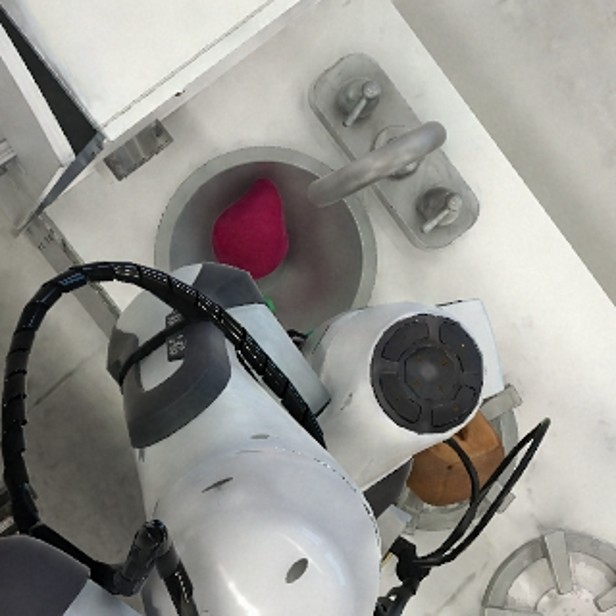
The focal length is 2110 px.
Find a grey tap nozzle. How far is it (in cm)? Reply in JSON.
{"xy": [393, 151], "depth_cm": 140.6}
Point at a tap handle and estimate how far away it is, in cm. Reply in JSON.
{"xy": [351, 97], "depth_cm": 152.8}
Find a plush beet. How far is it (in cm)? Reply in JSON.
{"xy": [258, 210], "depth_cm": 156.4}
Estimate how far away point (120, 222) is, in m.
1.535
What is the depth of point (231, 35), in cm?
116.7
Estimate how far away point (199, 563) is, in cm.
88.0
